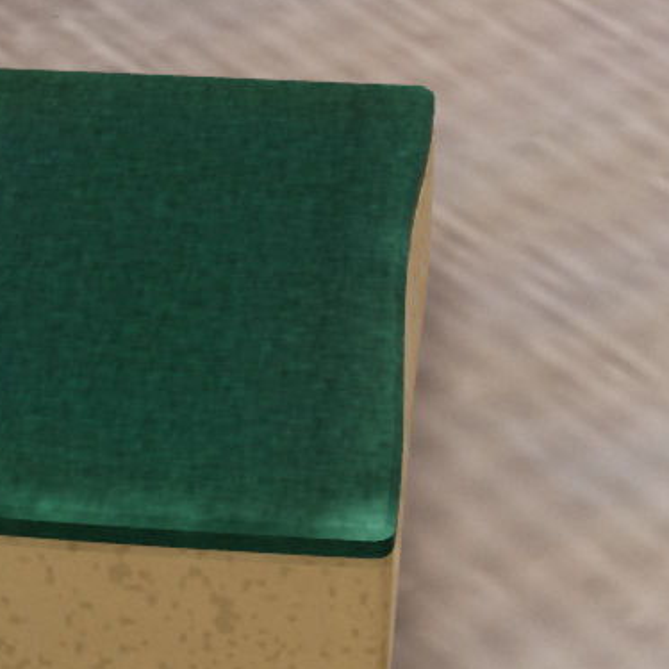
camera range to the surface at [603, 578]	37 centimetres.
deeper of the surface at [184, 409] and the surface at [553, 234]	The surface at [553, 234].
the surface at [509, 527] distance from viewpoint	38 centimetres.
